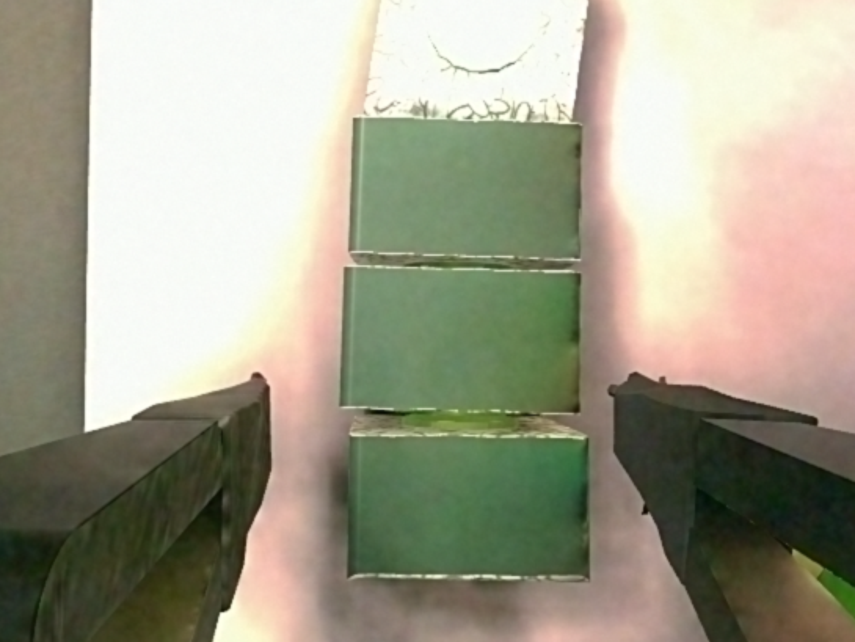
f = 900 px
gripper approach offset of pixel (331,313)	1.2 inches
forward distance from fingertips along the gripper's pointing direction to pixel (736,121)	1.9 inches
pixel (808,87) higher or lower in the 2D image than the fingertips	Higher
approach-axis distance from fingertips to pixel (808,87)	2.1 inches
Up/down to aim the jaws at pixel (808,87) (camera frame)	Up
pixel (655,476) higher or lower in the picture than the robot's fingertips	Lower
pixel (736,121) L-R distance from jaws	Right 2.3 inches
